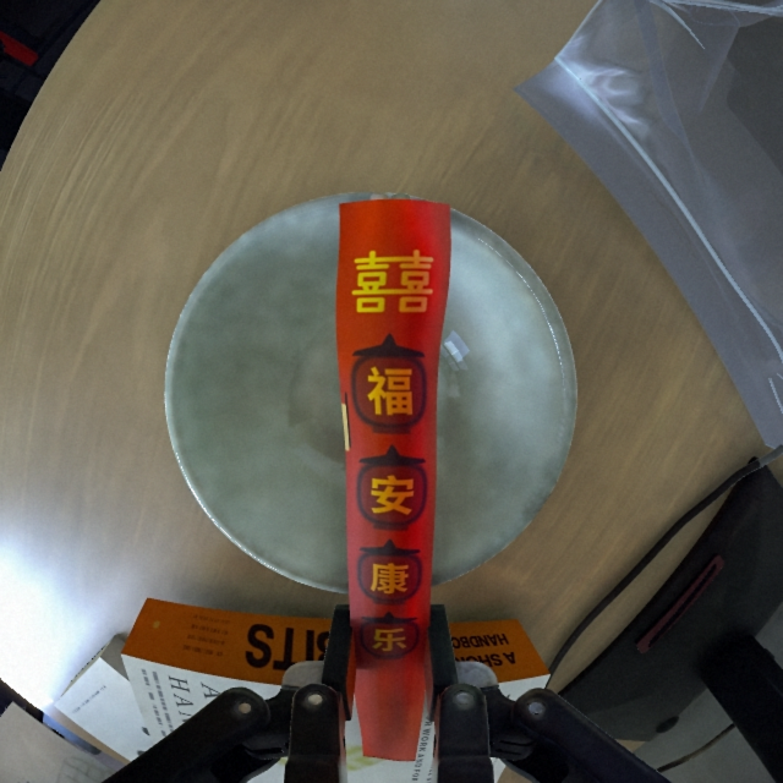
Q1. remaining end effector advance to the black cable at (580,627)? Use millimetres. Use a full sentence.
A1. For the fingertips to be even with the black cable at (580,627), the arm must advance 60 mm.

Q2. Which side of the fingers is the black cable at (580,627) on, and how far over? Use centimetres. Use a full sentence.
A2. Centering the tool tip on the black cable at (580,627) calls for a sideways translation of 11.8 cm to the right.

